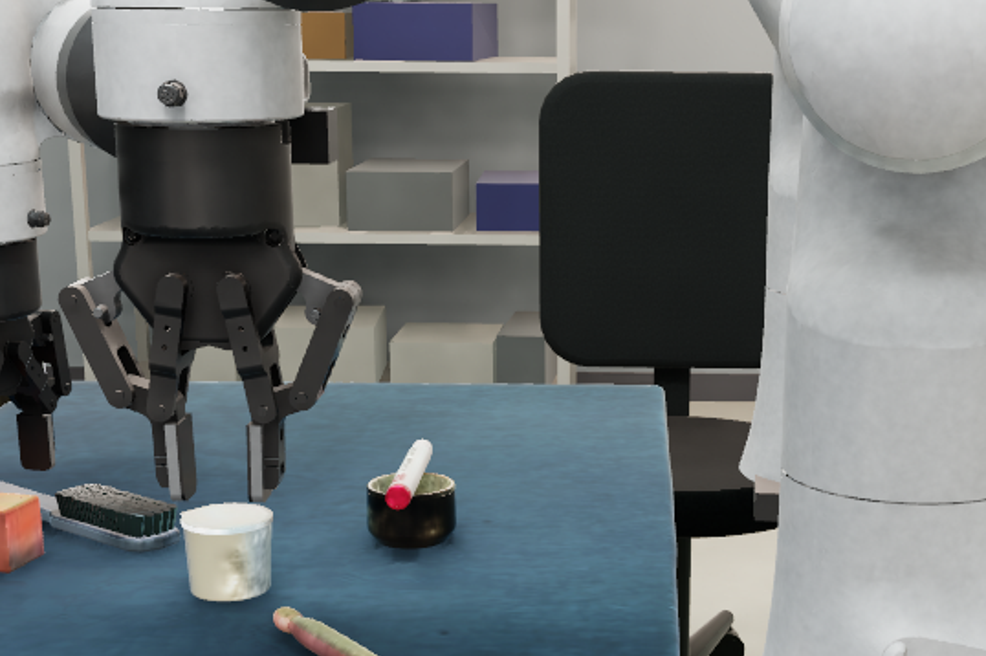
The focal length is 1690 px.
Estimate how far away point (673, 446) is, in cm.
248.7
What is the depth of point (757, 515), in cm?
119.8
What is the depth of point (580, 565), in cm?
109.5
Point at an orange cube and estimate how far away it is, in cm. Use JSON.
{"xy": [13, 545], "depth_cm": 107.0}
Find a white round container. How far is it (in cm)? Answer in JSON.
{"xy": [226, 568], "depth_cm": 101.5}
